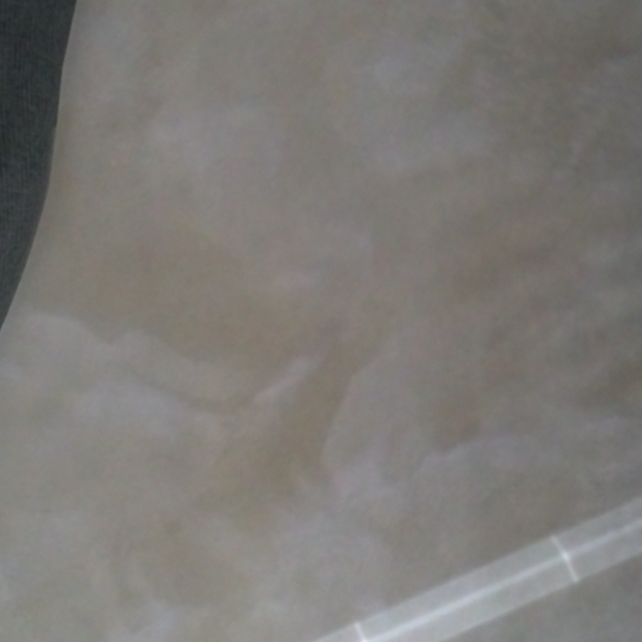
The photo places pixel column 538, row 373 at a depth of 21.6 centimetres.
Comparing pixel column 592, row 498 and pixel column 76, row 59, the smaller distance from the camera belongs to pixel column 76, row 59.
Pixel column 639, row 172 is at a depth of 20.9 centimetres.
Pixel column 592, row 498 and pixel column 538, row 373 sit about 3.2 centimetres from each other.
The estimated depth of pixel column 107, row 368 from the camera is 19.9 centimetres.
